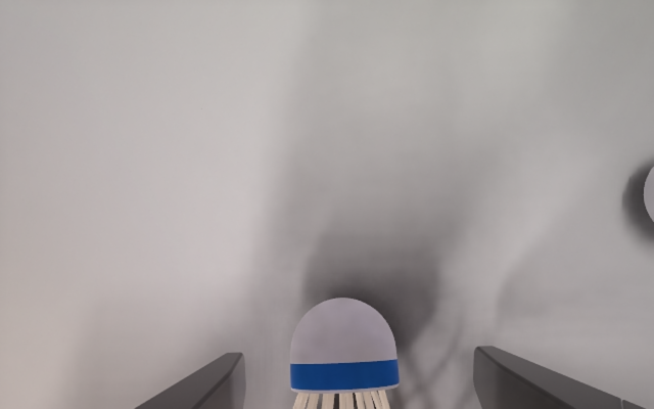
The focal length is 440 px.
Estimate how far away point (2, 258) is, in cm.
13.5
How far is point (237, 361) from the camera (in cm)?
9.7
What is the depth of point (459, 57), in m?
0.128
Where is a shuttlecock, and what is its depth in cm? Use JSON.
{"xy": [327, 352], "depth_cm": 9.9}
